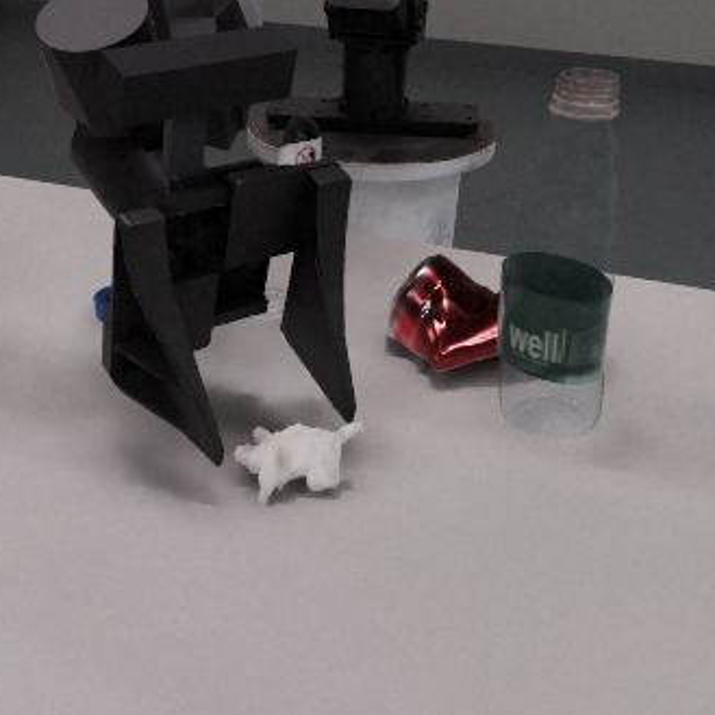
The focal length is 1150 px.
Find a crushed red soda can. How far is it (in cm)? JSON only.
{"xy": [448, 305], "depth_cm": 67.2}
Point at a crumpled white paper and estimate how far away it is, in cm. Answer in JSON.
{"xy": [292, 457], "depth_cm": 56.0}
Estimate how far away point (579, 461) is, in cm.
59.2
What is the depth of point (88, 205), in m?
0.917
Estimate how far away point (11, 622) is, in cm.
48.0
